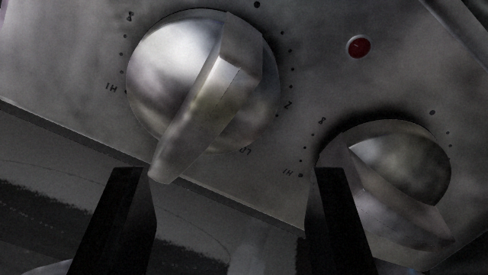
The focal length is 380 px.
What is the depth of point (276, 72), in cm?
11.9
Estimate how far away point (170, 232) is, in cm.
26.4
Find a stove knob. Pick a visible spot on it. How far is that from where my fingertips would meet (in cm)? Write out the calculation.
Where the fingertips would meet: pixel (229, 193), depth: about 9.6 cm
Stove knob: pixel (193, 92), depth: about 10.5 cm
Forward = object depth - fingertip depth = 10.5 - 9.6 = 0.9 cm
Right of the fingertips: about -1.1 cm
Down from the fingertips: about -2.7 cm
Straight-line distance = sqrt(forward^2 + right^2 + down^2) = sqrt(0.9^2 + (-1.1)^2 + (-2.7)^2) = 3.1 cm
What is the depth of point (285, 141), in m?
0.15
